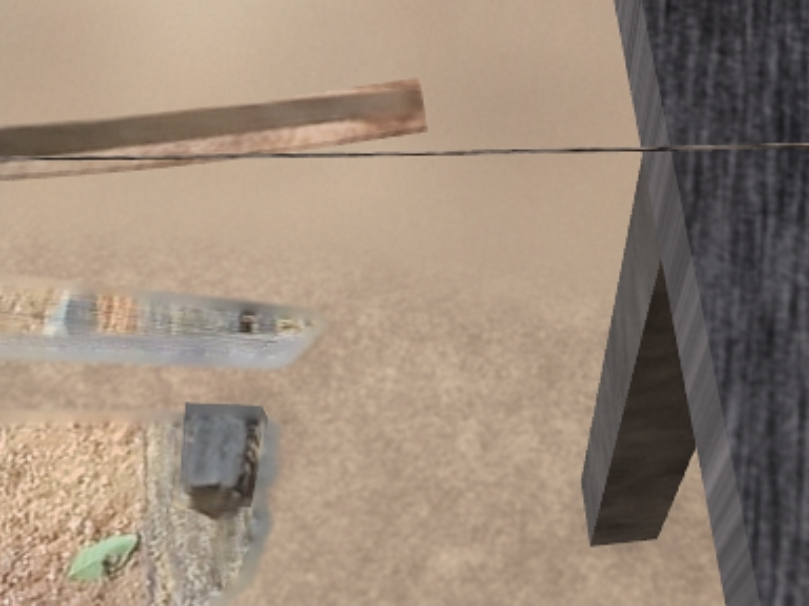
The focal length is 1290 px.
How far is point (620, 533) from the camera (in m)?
1.283
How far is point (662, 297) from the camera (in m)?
0.790
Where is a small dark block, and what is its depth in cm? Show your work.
Pixel: (222, 468)
Endpoints: (219, 509), (226, 404)
Span in the image = sqrt((226 - 219)**2 + (509 - 404)**2) = 105 px
Real span ~ 10.8 cm
Depth = focal length * real span / span in the image = 1290 * 10.8 / 105 = 132.7 cm
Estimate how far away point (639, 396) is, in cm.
94.0
